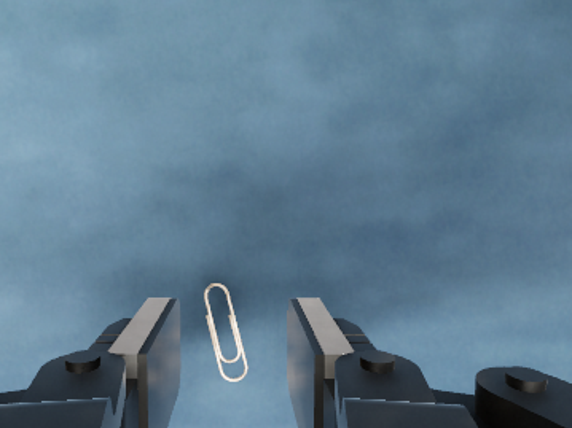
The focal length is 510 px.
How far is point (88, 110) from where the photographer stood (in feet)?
0.421

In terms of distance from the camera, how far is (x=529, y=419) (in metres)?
0.065

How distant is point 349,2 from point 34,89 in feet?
0.276

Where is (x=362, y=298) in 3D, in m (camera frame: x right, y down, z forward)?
(0.020, 0.023, 0.140)

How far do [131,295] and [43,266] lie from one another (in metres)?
0.024

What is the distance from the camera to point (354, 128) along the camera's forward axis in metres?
0.135

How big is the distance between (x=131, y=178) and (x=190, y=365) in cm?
5.3

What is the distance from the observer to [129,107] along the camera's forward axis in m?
0.129

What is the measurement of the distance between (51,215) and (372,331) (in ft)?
0.298

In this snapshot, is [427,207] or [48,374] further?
[427,207]

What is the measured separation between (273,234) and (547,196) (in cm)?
7.3

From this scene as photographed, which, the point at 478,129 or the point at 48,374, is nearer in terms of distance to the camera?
the point at 48,374

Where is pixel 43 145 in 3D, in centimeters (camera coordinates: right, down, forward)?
(-6.3, -1.8, 12.8)

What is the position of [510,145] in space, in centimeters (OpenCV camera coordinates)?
(5.8, -1.8, 14.0)

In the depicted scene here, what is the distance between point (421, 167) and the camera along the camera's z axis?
13.8 cm

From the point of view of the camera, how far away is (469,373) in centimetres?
14.5

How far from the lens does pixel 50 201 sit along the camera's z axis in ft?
0.426

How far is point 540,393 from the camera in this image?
6.9cm

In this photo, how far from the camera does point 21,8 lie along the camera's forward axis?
124 mm

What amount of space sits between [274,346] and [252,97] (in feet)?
0.218

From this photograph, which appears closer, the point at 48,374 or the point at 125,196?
the point at 48,374
